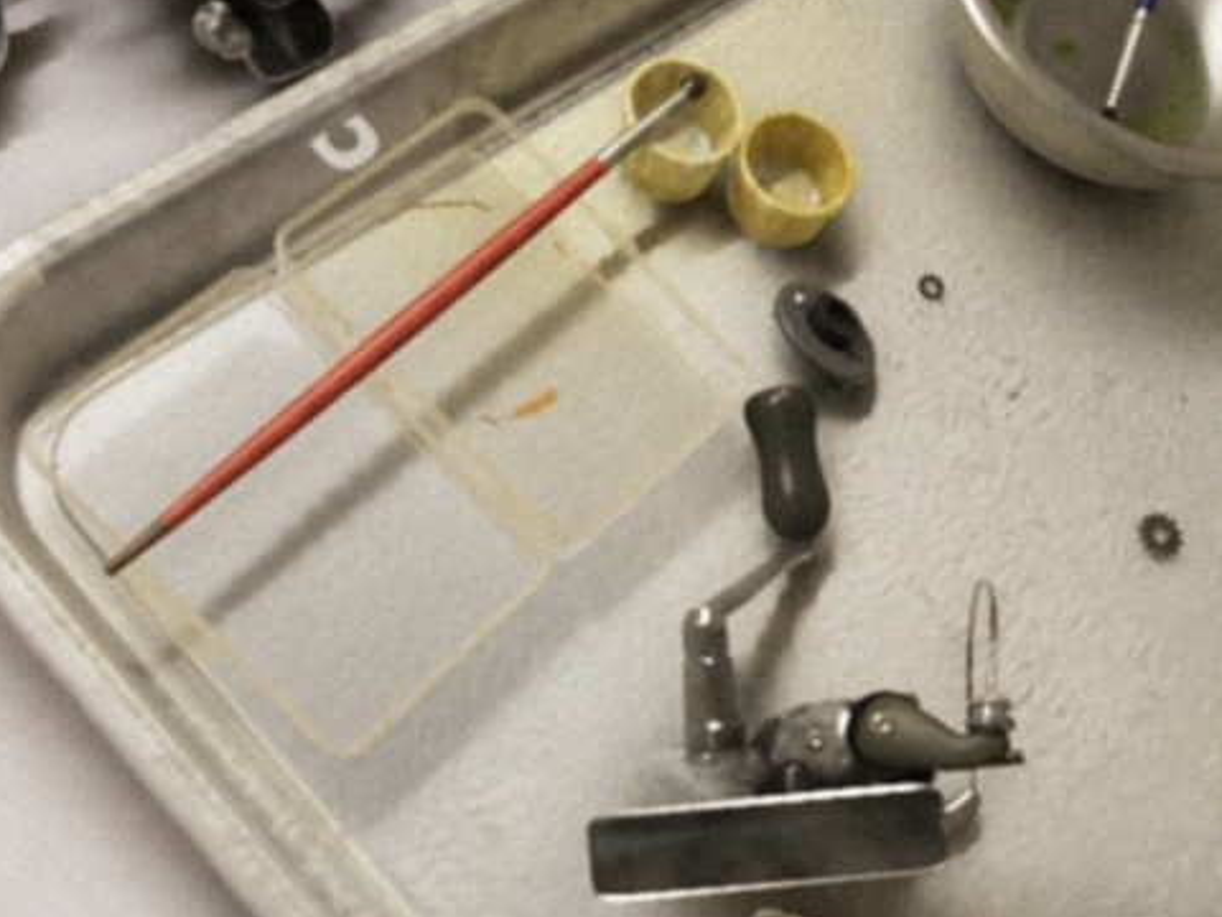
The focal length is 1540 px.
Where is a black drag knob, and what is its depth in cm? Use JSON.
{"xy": [836, 337], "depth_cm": 37.2}
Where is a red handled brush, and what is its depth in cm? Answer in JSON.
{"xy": [444, 289], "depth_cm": 33.5}
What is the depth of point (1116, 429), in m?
0.407
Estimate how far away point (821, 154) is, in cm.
39.0
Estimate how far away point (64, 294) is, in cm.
32.1
